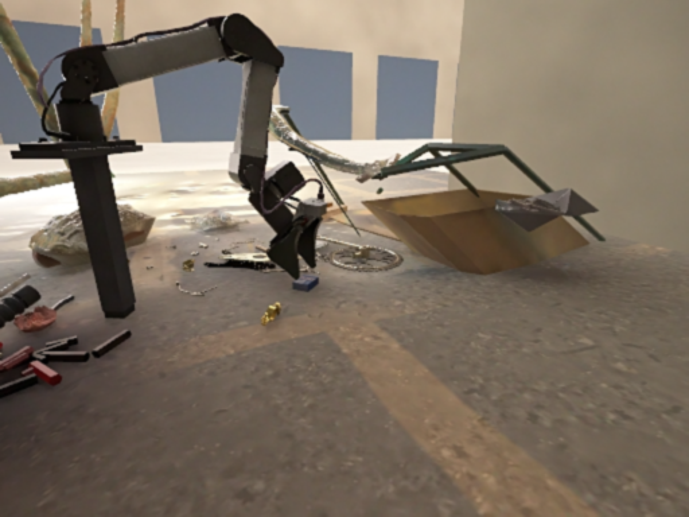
How far away does the open cardboard box at x=451, y=237 sit from the point where this was shot?
Options: 272.3cm | 155.6cm | 476.6cm | 88.9cm
88.9cm
How far off is the bicycle chainring at x=364, y=255 from whoever took this picture?
Options: 55.5cm | 203.2cm | 106.2cm
106.2cm
From the camera, how far is the point at x=280, y=248?
Options: 79.8cm | 118.4cm
79.8cm
